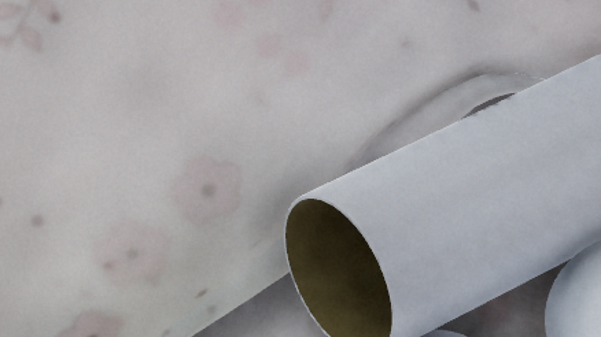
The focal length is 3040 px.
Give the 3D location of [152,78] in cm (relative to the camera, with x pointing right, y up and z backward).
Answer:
(-3.7, 2.2, -75.3)

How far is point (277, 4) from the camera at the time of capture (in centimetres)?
76.3

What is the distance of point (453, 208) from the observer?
2.427 feet

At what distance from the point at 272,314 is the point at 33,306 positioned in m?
0.080

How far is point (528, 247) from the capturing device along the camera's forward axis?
752 mm

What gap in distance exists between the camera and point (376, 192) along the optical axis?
2.420 ft

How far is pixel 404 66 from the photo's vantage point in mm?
781

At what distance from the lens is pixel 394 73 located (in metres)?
0.779

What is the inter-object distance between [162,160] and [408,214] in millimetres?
63

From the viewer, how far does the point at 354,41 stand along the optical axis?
769mm

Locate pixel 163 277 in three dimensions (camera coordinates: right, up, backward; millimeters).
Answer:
(-34, -27, -754)

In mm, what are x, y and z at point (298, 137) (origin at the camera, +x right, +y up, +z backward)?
(-1, 8, -762)

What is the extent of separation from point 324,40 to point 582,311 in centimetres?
9.5

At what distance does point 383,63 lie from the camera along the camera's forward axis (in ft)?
2.546

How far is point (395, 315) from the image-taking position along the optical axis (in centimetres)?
73.2
